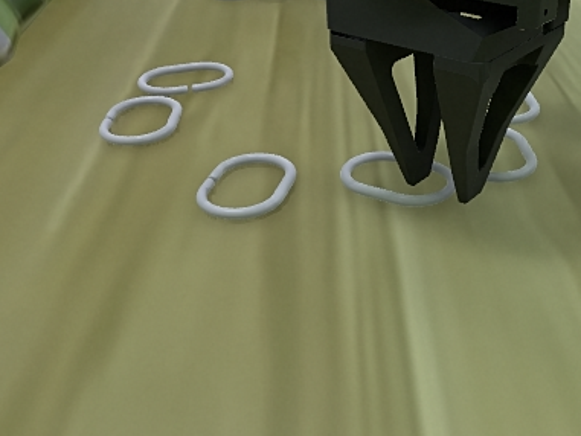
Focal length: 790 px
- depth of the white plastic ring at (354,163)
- Approximately 14.6 in.
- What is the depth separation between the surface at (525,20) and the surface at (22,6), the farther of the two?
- The surface at (22,6) is farther by 13.3 in.
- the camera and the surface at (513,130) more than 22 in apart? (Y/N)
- N
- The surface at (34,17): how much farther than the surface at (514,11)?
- About 11.9 in further away.
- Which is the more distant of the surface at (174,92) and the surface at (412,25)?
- Probably the surface at (174,92).
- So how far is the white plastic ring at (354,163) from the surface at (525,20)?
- Straight line: 5.5 in.
